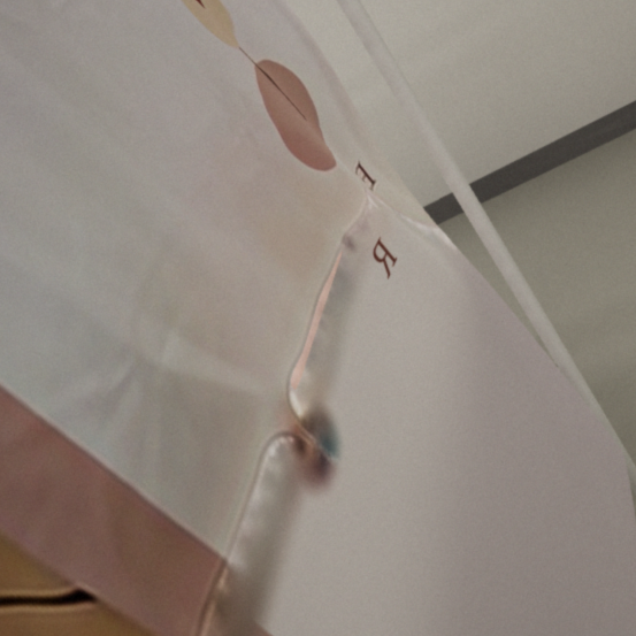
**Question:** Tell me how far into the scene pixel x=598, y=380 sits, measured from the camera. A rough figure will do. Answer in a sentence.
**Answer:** Pixel x=598, y=380 lies at roughly 1.6 m from the camera.

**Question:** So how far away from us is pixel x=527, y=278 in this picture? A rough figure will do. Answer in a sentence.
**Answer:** Looking through the camera, pixel x=527, y=278 is about 2.1 m away.

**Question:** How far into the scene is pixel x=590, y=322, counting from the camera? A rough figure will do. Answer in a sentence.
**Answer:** The camera is separated from pixel x=590, y=322 by 1.8 m.

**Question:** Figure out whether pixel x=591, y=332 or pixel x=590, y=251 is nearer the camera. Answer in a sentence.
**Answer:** Between pixel x=590, y=251 and pixel x=591, y=332, the one closer to the camera is pixel x=591, y=332.

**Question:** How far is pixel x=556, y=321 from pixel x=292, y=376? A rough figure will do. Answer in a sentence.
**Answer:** The straight-line distance between pixel x=556, y=321 and pixel x=292, y=376 is 1.6 m.

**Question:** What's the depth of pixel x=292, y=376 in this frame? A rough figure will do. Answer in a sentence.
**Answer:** Pixel x=292, y=376 lies at roughly 0.5 m from the camera.

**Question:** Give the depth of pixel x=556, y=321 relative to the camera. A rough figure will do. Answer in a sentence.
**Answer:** From the viewpoint of this photo, pixel x=556, y=321 is 1.9 m away.

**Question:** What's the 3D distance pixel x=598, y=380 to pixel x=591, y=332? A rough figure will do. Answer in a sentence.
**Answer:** As the crow flies, pixel x=598, y=380 to pixel x=591, y=332 is 0.2 m.

